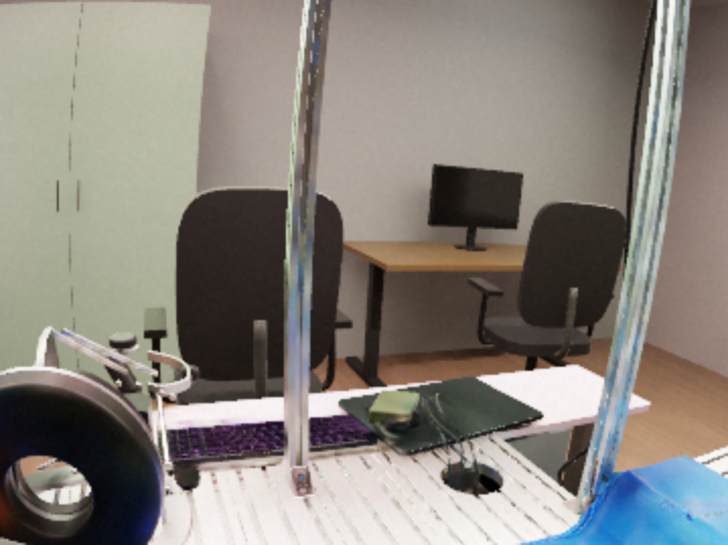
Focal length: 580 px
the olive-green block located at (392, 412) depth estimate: 985 millimeters
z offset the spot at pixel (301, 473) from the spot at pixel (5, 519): 317 millimeters
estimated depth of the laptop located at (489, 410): 1075 millimeters
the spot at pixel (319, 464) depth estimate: 867 millimeters
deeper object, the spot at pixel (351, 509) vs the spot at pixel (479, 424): the spot at pixel (479, 424)
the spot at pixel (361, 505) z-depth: 760 millimeters
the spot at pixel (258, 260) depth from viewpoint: 1537 millimeters
